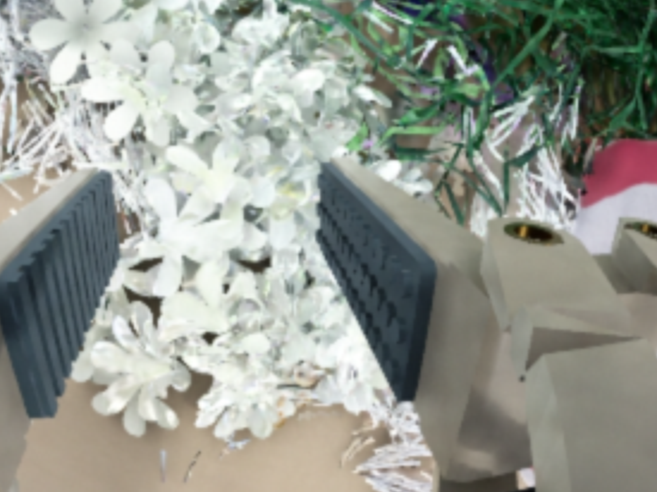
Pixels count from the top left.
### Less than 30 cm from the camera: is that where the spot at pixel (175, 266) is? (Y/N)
Y

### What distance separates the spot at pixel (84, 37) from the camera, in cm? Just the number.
13.2

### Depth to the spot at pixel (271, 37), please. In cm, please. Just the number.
12.9

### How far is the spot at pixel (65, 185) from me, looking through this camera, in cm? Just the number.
7.8

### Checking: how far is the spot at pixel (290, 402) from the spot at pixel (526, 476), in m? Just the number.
0.103

